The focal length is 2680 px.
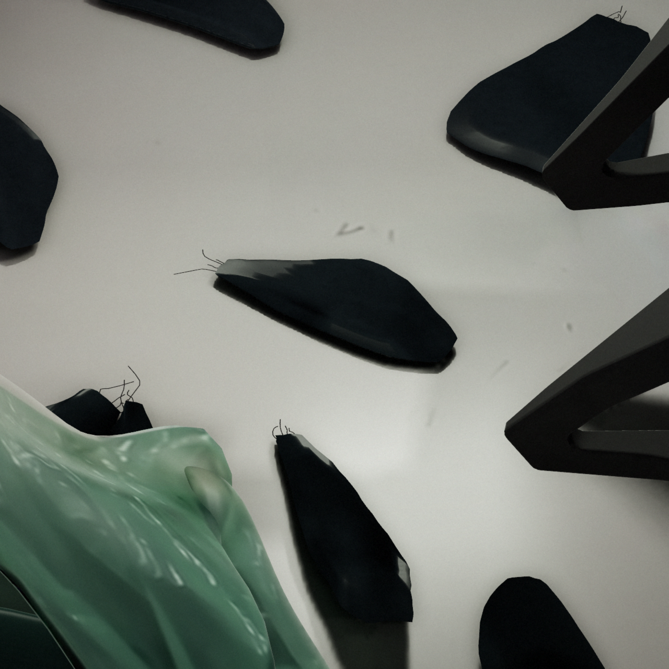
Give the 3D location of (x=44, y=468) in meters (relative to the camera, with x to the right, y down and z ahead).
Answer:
(-0.060, 0.027, 0.550)

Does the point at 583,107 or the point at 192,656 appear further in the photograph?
the point at 583,107

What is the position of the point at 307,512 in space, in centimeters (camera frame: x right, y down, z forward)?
(-0.7, 4.3, 65.2)

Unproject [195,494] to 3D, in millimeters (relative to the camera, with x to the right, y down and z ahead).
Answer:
(-30, 35, 581)

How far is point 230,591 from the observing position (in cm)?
54.8

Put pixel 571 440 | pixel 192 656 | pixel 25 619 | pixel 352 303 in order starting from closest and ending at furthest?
1. pixel 192 656
2. pixel 25 619
3. pixel 571 440
4. pixel 352 303

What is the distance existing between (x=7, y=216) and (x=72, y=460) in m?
0.16

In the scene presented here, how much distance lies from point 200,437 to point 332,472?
7.7 cm

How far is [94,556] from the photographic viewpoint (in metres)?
0.54

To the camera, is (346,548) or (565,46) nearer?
(346,548)

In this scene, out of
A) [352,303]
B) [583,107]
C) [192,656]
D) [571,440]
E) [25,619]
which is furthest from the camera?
[583,107]

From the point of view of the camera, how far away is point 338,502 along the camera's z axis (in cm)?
65.5

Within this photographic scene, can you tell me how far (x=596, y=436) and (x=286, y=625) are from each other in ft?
0.30

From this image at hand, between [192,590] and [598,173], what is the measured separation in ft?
0.60

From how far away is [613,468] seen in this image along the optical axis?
23.94 inches

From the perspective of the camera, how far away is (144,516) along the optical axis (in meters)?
0.55

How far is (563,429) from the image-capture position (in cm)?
60.3

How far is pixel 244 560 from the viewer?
0.57 metres

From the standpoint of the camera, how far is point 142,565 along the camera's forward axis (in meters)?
0.54

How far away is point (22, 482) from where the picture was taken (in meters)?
0.54

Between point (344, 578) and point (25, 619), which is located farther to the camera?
point (344, 578)

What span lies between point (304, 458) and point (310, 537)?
0.089 feet

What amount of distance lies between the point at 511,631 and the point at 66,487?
0.428 feet
